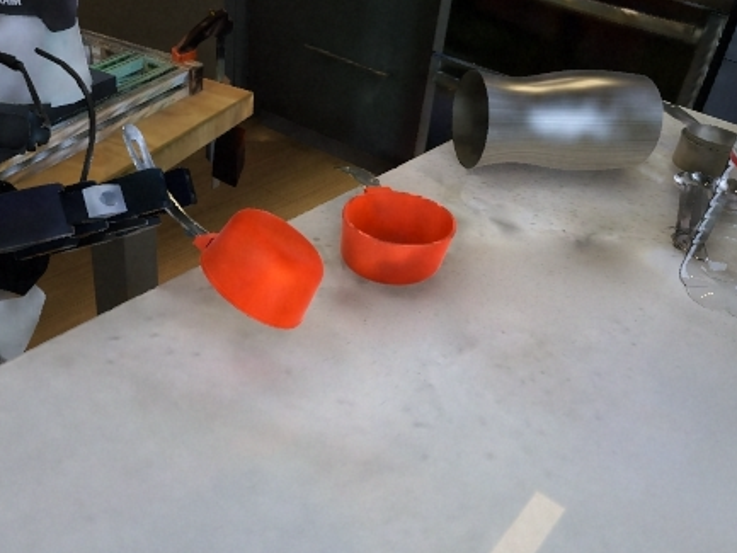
Using depth, how far is the steel measuring cup at (722, 136) from the red measuring cup at (288, 278)? Give it in cm. No need to be exact.
~52 cm
Say the depth of the steel measuring cup at (722, 136). Give it in cm. No need to be exact.
~70 cm
From the viewpoint of this shot, is the red measuring cup at (288, 278) under 30 cm away?
no
Please tell me the depth of the spot at pixel (38, 302) as seen from the camera. Give it in cm. No need to be exact.
~53 cm
Compare the depth of the silver metal container at (627, 104) and the spot at pixel (441, 85). Which is farther?
the spot at pixel (441, 85)
The spot at pixel (433, 298) — depth? Give it in cm. No need to be exact.
~47 cm
How far away does the spot at pixel (504, 262) sit from the point where this was shot? Give it in cm. No need to be exact.
~52 cm
